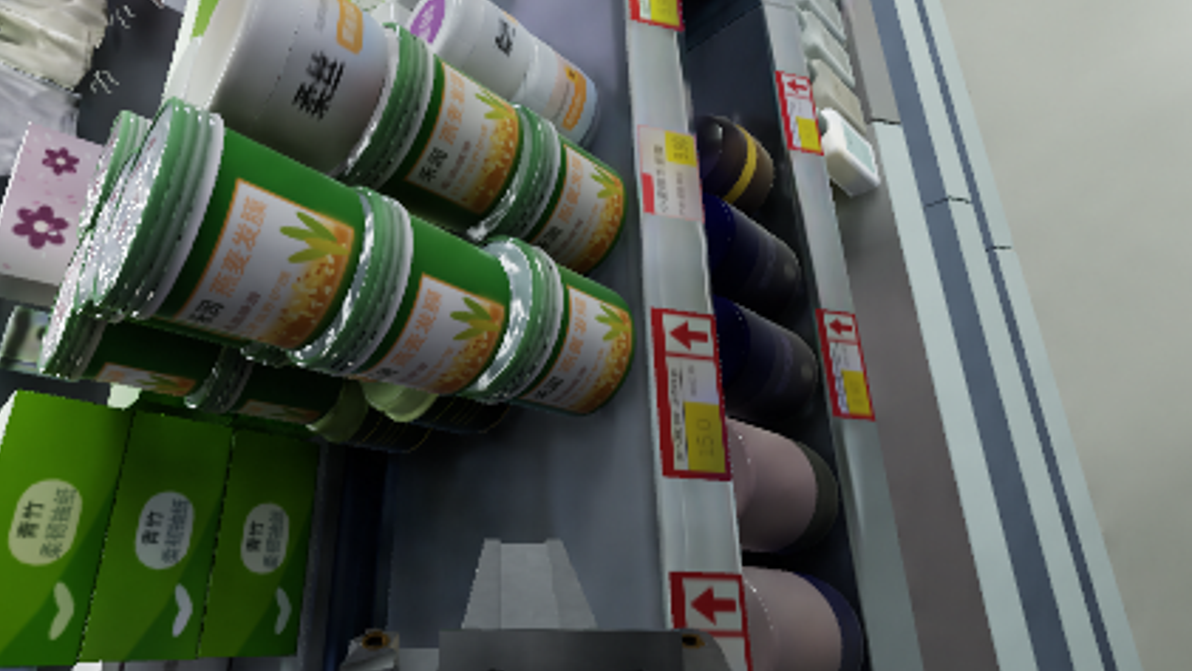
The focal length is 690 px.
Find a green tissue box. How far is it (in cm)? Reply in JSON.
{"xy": [66, 448], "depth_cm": 52.1}
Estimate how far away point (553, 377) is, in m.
0.392
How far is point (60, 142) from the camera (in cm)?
79.6
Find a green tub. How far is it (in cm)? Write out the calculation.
Position in the image: (443, 301)
Endpoints: (416, 389), (468, 243)
Apparent span = sqrt((468 - 416)^2 + (389 - 243)^2) = 155 px
Actual span ≈ 8.4 cm
Depth = focal length * actual span / apparent span = 690 * 8.4 / 155 = 37.4 cm
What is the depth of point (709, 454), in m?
0.399
